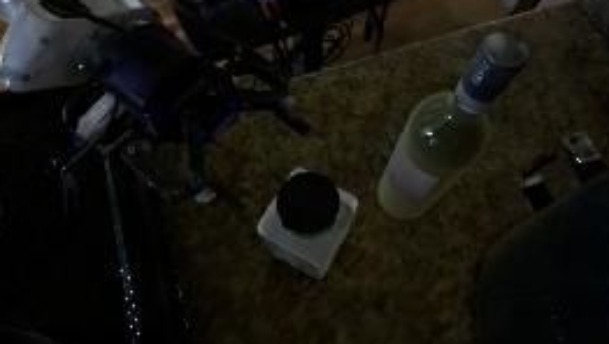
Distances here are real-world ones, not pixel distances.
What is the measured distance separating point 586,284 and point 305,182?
232 millimetres

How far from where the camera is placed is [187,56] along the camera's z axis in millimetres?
320

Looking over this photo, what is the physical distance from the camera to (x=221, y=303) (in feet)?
1.53

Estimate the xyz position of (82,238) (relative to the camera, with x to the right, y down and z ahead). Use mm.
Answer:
(-224, 64, 447)

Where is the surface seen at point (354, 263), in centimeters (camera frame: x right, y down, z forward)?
(6.9, 11.0, 47.1)

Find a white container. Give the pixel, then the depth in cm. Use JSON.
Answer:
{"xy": [301, 249], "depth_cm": 35.0}

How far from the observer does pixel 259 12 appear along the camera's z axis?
2.441 ft

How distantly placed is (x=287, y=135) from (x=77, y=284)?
0.911ft

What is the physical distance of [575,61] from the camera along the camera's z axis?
0.56m

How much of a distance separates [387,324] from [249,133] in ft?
1.00

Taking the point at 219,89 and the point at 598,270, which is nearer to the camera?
the point at 598,270

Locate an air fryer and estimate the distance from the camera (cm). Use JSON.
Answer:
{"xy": [521, 256], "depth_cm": 34.0}

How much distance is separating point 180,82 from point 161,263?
216mm

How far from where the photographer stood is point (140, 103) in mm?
319

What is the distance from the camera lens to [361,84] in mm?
560

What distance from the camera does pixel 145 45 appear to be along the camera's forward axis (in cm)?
30.4

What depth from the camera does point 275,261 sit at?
1.566 feet

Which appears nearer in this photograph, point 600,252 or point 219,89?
point 600,252

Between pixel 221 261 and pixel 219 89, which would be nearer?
pixel 219 89

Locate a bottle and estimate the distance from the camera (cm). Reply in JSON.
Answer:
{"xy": [433, 124], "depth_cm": 29.0}
